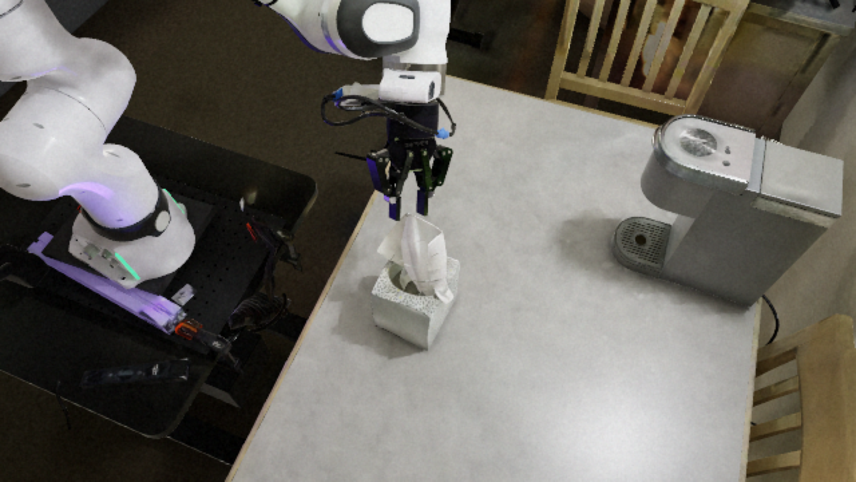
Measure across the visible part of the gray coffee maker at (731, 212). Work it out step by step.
Real size ≈ 27.4 cm
Edges: (644, 166), (804, 252)
Apparent size = sqrt((804 - 644)^2 + (252 - 166)^2) = 182 px
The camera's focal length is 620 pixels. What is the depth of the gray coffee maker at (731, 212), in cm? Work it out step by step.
Depth = focal length * real size / apparent size = 620 * 27.4 / 182 = 93.3 cm
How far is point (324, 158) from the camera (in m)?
2.275
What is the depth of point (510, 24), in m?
2.666
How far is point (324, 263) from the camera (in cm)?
204.0
